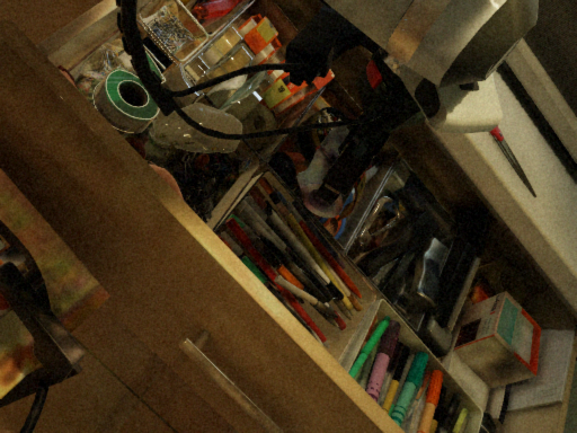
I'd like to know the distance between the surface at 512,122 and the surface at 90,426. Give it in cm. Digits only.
99.5
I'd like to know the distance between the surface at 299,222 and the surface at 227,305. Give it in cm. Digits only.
23.6
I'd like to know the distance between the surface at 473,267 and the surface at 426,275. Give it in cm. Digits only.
10.6
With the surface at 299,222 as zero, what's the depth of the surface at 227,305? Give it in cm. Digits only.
-21.2
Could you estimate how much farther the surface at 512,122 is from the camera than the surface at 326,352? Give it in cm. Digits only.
30.9
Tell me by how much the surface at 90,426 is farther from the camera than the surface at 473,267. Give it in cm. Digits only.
36.6
